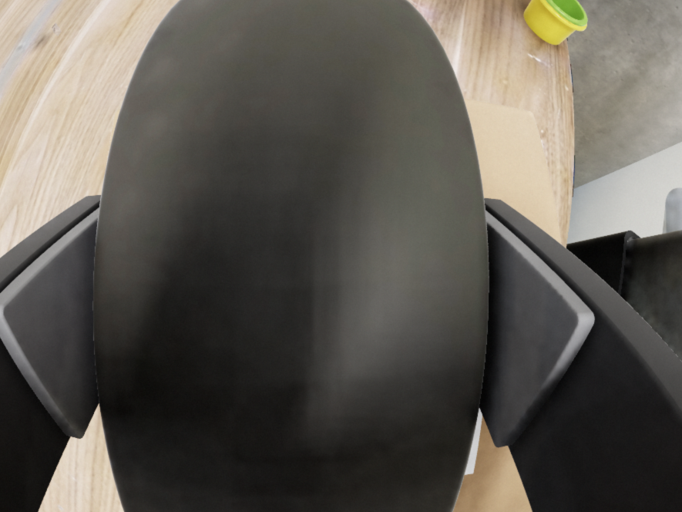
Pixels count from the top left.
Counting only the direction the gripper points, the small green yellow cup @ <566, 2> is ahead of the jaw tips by 19.8 centimeters.
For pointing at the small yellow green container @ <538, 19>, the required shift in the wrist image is up.
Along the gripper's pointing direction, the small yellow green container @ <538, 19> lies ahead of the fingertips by 19.8 centimeters.
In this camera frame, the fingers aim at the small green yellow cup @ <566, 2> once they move up.
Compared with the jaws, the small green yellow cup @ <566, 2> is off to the right.
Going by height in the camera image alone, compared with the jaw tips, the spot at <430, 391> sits lower.
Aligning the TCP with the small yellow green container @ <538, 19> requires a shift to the right.
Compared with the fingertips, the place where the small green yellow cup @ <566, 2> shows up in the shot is higher.
